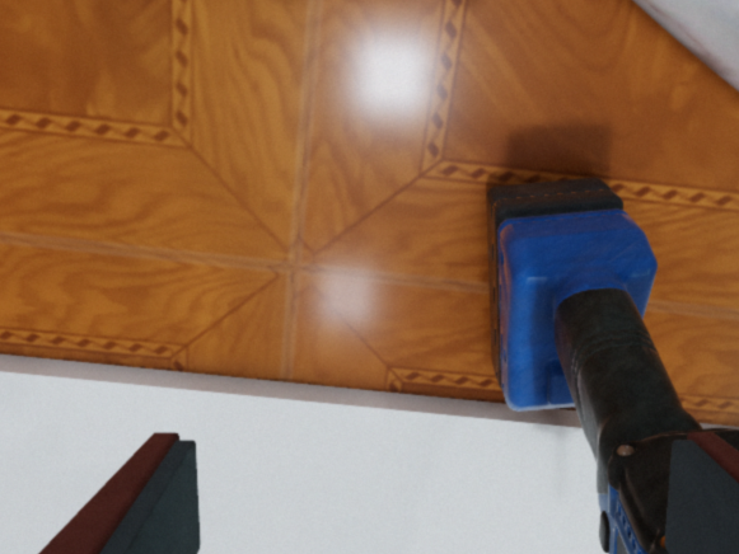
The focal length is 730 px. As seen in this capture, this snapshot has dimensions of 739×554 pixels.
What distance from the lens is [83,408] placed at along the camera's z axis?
47.7cm

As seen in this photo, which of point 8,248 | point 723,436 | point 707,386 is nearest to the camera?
point 723,436

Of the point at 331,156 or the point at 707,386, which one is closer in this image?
the point at 331,156

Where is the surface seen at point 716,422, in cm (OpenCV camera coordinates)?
(24.3, 10.2, 50.5)

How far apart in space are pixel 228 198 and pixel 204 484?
20.5 cm

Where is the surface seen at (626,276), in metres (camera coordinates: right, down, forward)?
(0.123, 0.000, 0.345)

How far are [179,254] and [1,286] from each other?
11.7cm

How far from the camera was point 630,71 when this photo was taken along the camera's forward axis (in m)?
0.403

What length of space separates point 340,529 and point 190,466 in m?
0.433

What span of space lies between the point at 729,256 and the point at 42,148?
0.420 meters

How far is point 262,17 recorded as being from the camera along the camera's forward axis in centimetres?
39.1

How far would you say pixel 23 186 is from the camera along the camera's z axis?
0.433 meters

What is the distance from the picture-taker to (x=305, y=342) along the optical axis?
478 millimetres

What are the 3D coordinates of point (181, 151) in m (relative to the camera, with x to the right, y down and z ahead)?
(-0.110, -0.073, 0.423)

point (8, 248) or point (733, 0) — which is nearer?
point (733, 0)

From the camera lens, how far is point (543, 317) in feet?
1.199

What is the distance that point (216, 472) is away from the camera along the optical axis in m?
0.499

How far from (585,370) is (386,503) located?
25.5 centimetres

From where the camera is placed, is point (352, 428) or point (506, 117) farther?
point (352, 428)

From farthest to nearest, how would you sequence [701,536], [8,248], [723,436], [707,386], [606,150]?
[707,386] → [8,248] → [606,150] → [723,436] → [701,536]

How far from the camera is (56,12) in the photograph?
0.390 meters

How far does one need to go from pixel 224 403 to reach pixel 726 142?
34.7 centimetres

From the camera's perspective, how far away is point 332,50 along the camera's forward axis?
0.398 meters
